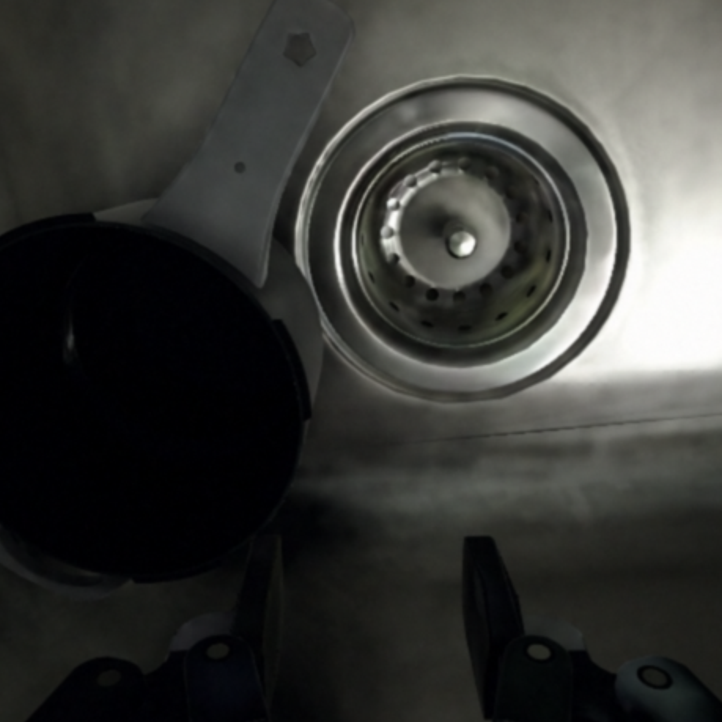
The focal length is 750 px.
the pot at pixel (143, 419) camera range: 304 mm
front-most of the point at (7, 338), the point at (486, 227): The point at (7, 338)
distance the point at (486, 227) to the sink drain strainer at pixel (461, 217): 11 mm
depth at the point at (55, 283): 281 mm
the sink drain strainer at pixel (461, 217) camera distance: 303 mm
